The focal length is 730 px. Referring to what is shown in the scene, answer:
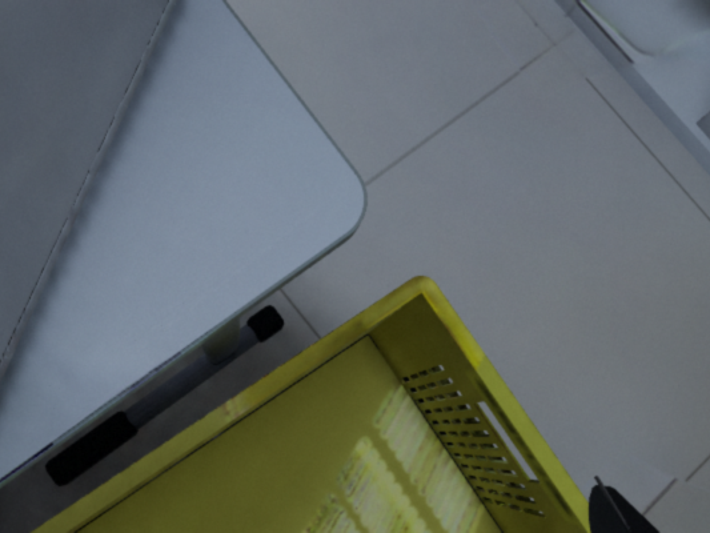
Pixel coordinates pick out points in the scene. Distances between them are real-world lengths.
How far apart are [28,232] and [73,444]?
0.842m

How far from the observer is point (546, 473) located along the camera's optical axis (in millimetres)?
677

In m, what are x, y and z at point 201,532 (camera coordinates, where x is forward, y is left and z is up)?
(0.889, 0.188, -0.325)

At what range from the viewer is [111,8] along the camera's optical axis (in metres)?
0.409

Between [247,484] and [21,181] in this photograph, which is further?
[247,484]

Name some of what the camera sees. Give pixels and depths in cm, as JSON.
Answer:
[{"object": "yellow crate", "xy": [287, 459], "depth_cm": 92.4}]

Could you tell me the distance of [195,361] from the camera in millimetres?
1207

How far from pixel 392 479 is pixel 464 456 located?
101 mm

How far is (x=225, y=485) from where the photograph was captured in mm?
905

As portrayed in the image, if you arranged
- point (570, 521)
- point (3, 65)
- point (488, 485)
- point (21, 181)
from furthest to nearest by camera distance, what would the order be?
point (488, 485)
point (570, 521)
point (21, 181)
point (3, 65)

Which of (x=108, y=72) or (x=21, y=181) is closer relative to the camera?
(x=21, y=181)

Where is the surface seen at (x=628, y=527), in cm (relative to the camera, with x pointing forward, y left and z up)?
(7.9, -2.9, -2.8)

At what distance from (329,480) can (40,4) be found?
0.714m

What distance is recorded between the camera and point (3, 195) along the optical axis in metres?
0.363

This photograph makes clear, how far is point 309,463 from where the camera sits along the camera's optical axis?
3.041 ft

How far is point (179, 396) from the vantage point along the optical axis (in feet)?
3.904

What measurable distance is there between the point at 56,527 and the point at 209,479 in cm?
31.6

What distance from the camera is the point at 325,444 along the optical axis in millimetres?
935
